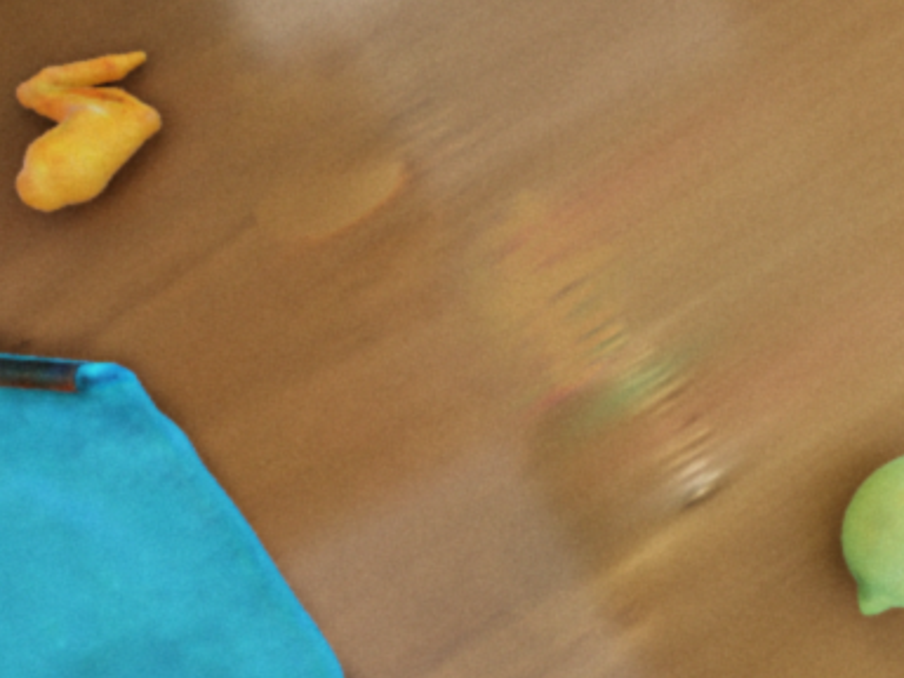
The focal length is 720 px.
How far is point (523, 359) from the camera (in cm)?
29.3
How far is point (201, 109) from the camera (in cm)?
29.9
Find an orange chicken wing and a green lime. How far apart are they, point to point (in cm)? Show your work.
Orange chicken wing: at (74, 177), depth: about 27.5 cm
Green lime: at (900, 533), depth: about 24.9 cm
Gap in the image plane: about 32.9 cm
Depth gap = 27.5 - 24.9 = 2.6 cm
Distance = sqrt(gap in the image plane^2 + depth gap^2) = sqrt(32.9^2 + 2.6^2) = 33.0 cm
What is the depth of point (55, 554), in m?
0.283
